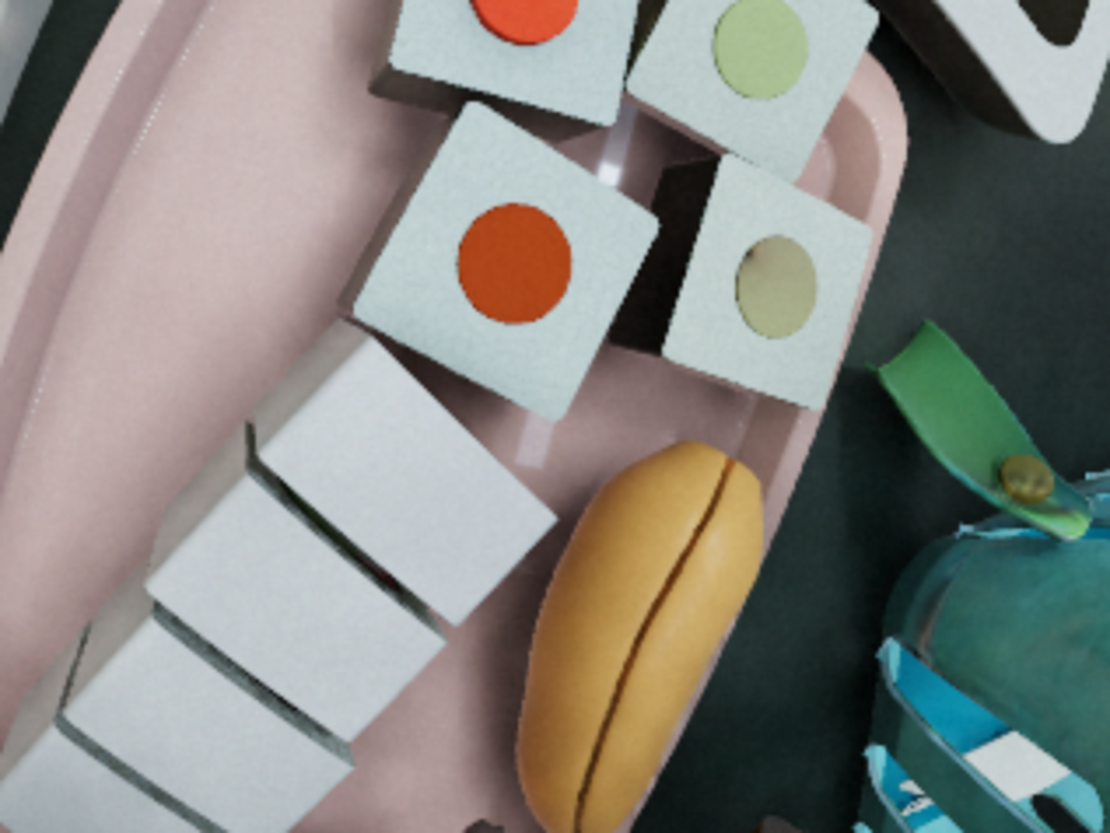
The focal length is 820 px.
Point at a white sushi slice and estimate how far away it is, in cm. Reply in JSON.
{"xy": [404, 505], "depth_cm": 10.3}
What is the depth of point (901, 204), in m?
0.18
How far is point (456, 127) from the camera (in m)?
0.12
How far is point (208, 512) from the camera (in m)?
0.10
